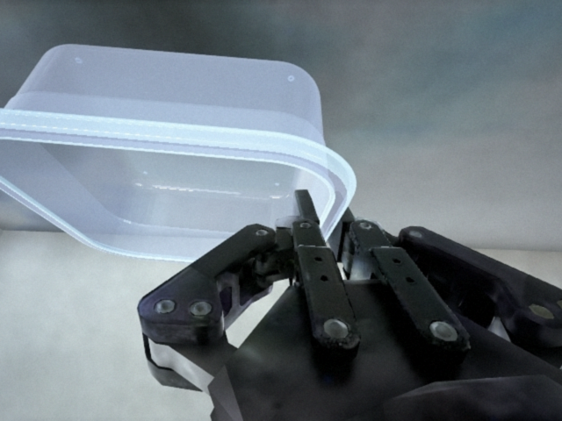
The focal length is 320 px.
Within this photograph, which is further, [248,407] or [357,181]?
[357,181]

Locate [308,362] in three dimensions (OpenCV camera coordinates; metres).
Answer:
(0.006, 0.036, 0.074)

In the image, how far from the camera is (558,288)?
101 mm

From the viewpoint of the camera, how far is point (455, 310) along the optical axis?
0.118 metres

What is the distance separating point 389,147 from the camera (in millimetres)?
210

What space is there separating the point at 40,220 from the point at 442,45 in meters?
0.413

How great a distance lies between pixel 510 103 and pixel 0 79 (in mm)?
278

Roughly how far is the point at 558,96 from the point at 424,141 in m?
0.063

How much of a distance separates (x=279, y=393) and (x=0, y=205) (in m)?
0.391

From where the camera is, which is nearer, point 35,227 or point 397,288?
point 397,288

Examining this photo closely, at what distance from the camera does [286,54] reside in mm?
151

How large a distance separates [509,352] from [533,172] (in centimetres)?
19.8

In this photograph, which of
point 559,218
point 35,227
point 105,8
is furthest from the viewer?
point 35,227

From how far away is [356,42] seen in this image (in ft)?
0.473

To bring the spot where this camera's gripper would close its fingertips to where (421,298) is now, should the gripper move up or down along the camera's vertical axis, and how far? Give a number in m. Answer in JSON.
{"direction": "down", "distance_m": 0.026}

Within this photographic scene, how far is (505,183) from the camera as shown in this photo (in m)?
0.243

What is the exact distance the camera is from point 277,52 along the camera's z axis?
0.149 metres

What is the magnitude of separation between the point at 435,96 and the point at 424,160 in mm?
60

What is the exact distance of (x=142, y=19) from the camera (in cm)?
13.6

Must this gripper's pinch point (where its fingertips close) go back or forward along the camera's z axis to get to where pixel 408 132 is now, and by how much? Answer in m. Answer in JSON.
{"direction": "forward", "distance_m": 0.021}

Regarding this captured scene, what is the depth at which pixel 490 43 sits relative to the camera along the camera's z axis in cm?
14.3

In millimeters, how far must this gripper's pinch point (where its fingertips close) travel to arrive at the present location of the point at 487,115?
109

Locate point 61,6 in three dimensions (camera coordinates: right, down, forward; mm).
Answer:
(-95, -88, 132)

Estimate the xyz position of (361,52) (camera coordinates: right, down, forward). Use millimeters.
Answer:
(37, -73, 148)

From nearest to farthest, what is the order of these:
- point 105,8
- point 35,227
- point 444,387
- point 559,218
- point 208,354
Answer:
point 444,387
point 208,354
point 105,8
point 559,218
point 35,227

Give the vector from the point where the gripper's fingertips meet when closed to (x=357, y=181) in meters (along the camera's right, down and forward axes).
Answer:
(0.041, -0.020, 0.074)

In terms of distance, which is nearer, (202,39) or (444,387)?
(444,387)
